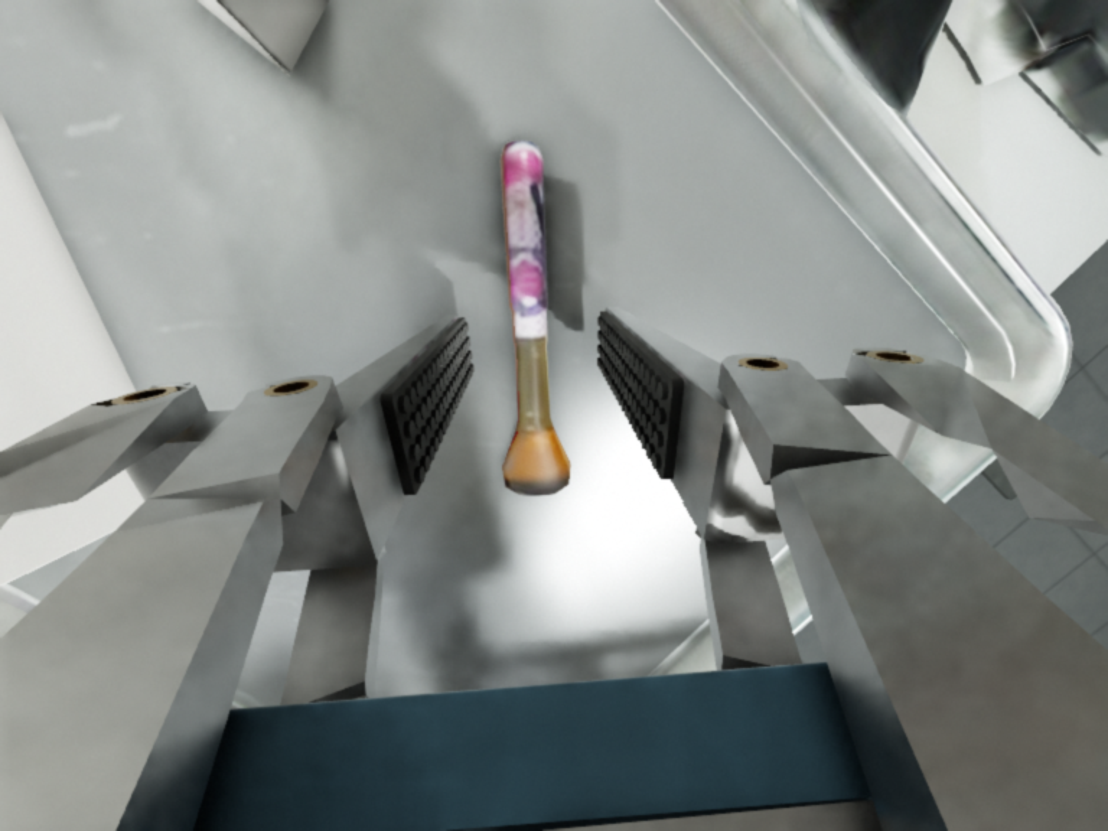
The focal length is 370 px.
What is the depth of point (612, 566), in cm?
18.9
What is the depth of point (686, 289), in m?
0.158
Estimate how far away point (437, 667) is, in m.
0.201
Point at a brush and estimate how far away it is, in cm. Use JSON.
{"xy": [538, 439], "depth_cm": 16.5}
